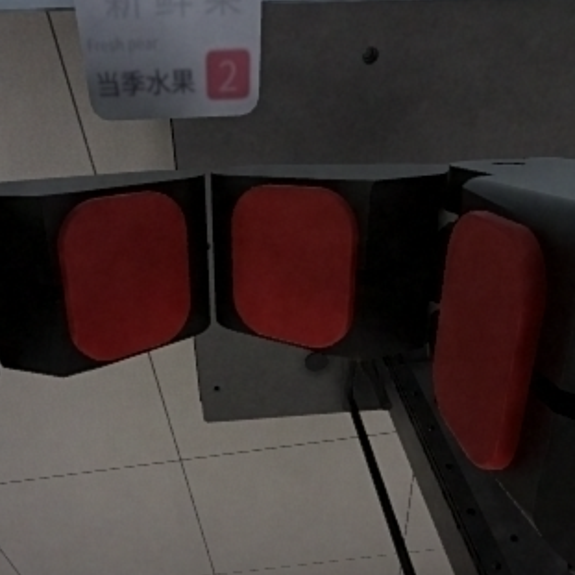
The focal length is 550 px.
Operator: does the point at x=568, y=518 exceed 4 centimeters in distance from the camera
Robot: yes
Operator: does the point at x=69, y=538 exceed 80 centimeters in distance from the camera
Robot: yes
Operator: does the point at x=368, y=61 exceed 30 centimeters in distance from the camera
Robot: yes
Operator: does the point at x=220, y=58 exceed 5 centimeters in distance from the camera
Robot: yes
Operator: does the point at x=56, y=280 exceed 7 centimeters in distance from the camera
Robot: yes
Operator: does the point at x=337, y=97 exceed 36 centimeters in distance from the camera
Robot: yes
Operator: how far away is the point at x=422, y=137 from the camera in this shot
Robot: 51.4 centimeters
